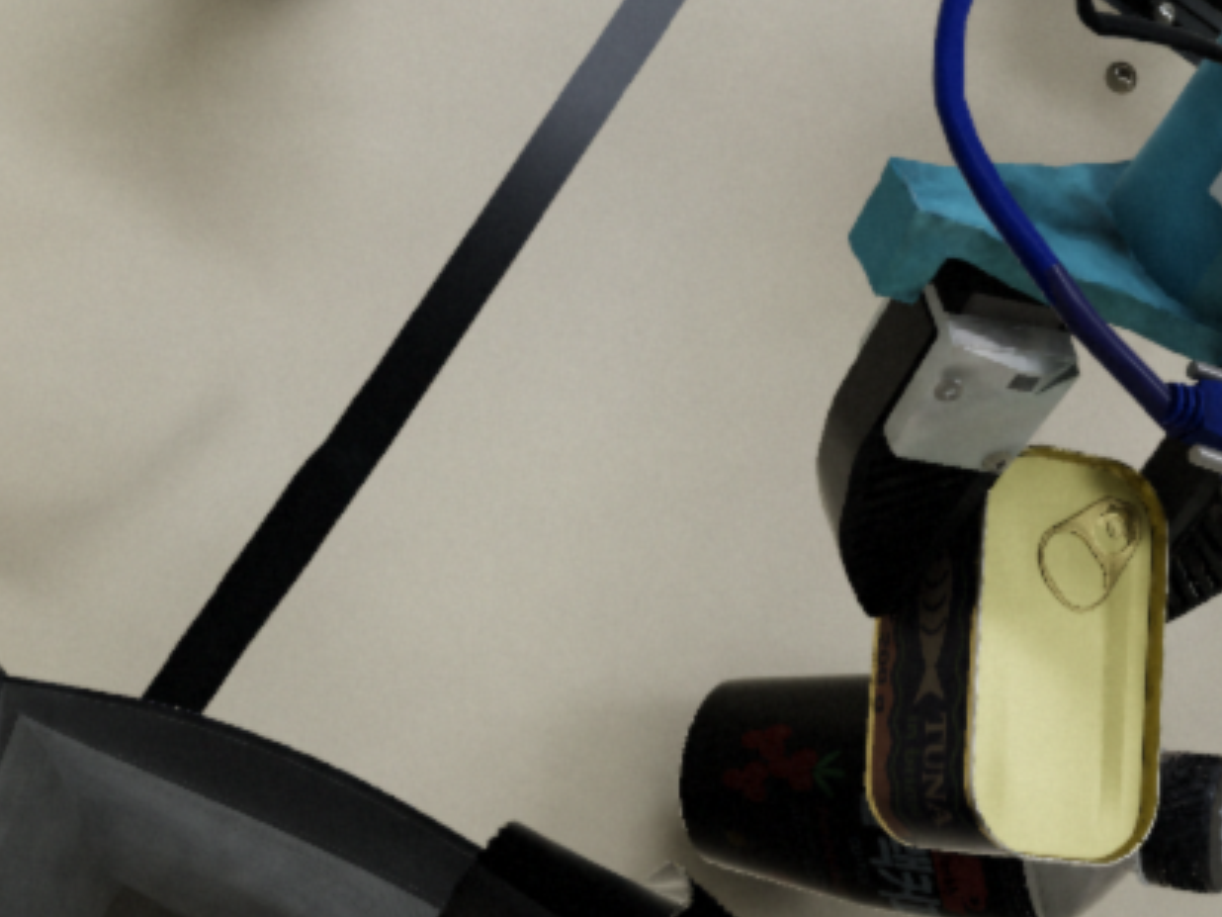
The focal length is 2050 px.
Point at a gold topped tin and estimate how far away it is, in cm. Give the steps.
Position in the image: (1072, 669)
Edge pixels: (872, 647), (1165, 660)
Apparent size = sqrt((1165 - 872)^2 + (660 - 647)^2) = 293 px
True size ≈ 7.2 cm
Depth = focal length * true size / apparent size = 2050 * 7.2 / 293 = 50.4 cm
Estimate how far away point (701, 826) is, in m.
0.650
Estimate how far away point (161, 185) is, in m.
0.688
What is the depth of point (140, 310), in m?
0.682
